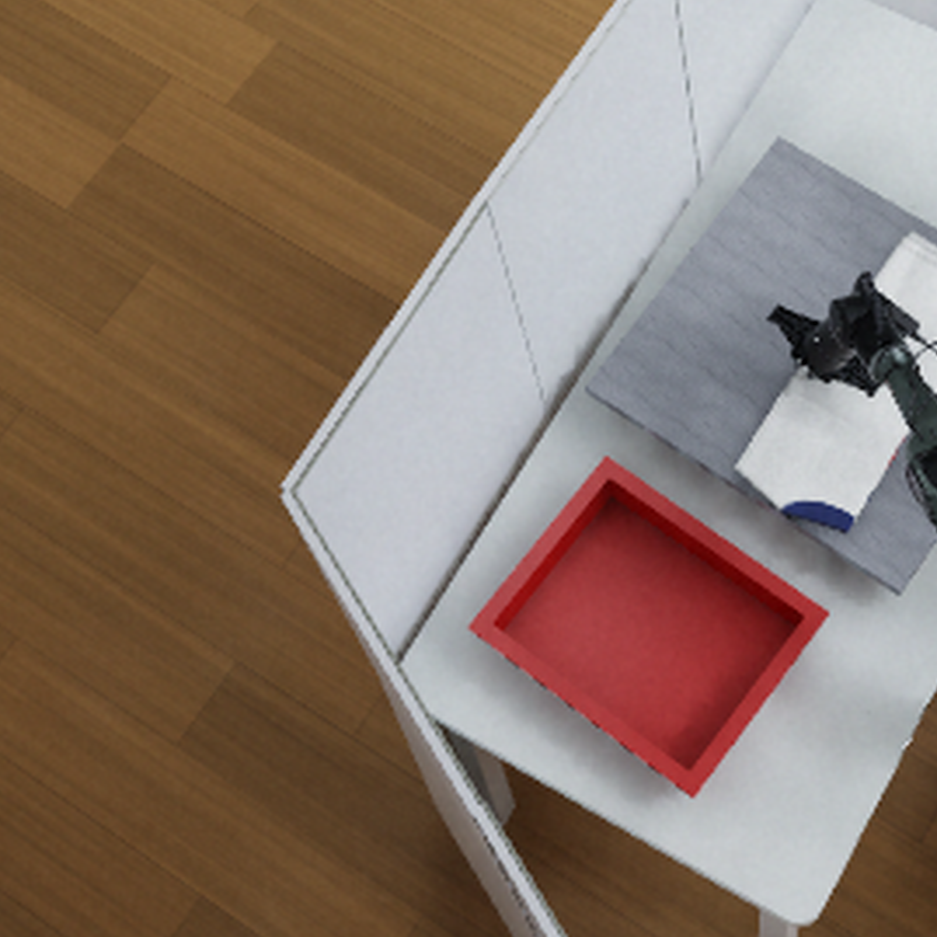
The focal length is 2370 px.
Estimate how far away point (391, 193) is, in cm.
416.6
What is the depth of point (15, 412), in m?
4.000
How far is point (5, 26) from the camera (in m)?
4.385
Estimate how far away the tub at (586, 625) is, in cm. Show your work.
True size ≈ 34.5 cm
Edges: (539, 539), (762, 706)
Size in the image = √((762 − 539)² + (706 − 539)²) = 279 px
Distance = focal length × true size ÷ size in the image = 2370 × 34.5 ÷ 279 = 293.1 cm
